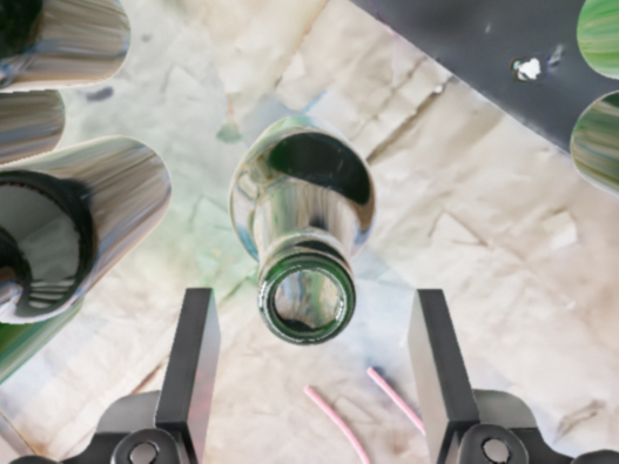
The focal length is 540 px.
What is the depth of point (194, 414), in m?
0.114
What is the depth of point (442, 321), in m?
0.127
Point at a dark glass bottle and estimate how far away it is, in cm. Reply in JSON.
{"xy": [321, 196], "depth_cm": 19.3}
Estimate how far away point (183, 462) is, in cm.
11.1
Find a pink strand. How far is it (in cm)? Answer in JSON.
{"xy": [338, 419], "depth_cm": 43.3}
